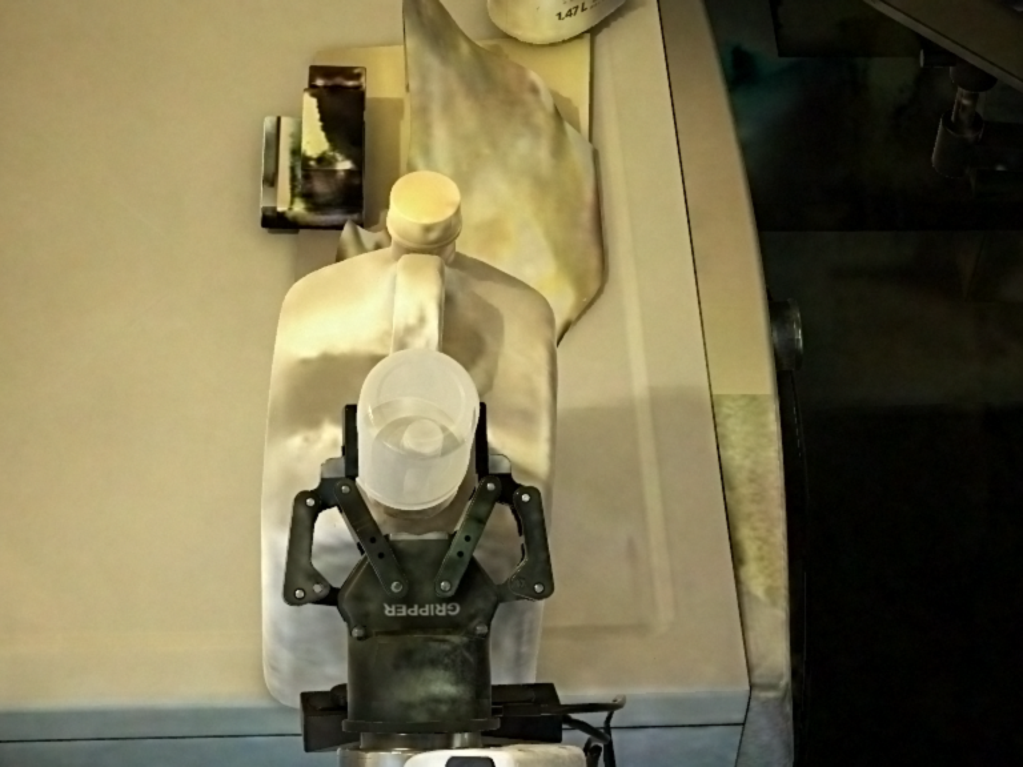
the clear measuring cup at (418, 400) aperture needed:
6 cm
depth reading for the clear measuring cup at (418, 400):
153 cm
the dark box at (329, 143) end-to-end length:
11 cm
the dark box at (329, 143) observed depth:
196 cm
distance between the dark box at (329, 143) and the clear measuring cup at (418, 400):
47 cm
